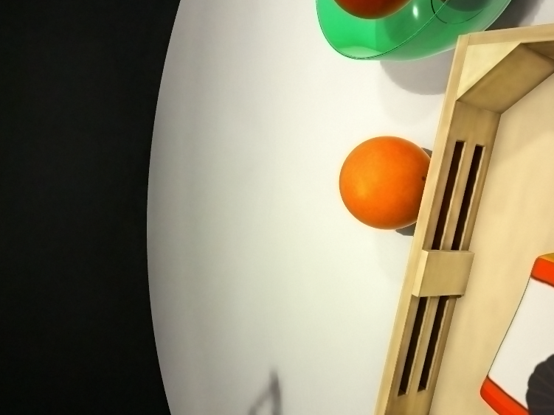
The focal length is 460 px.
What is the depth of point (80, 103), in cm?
100.6
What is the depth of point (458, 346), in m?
0.32
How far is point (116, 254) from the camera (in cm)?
108.2
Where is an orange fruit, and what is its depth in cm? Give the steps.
Position in the image: (392, 197)
Endpoints: (371, 226), (391, 136)
Span in pixels = √((391 - 371)² + (226 - 136)²) = 92 px
True span ≈ 6.6 cm
Depth = focal length × true span / span in pixels = 460 × 6.6 / 92 = 33.0 cm
